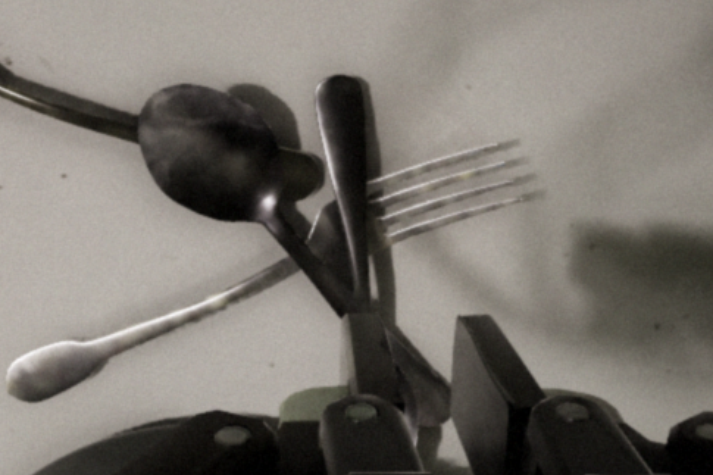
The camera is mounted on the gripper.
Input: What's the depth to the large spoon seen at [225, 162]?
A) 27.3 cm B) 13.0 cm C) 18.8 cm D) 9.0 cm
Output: A) 27.3 cm
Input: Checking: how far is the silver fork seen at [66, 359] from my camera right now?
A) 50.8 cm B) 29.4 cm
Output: B) 29.4 cm
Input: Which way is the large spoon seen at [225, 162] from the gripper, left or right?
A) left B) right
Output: A) left
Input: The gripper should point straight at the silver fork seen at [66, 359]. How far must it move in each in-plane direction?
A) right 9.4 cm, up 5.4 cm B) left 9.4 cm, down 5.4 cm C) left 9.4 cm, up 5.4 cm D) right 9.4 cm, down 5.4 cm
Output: B) left 9.4 cm, down 5.4 cm
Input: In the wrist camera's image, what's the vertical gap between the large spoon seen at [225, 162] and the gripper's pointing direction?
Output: Up 1.3 cm.
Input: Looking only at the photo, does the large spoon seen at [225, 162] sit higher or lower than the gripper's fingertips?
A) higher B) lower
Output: A) higher
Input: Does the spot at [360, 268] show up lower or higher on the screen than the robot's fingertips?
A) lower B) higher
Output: B) higher
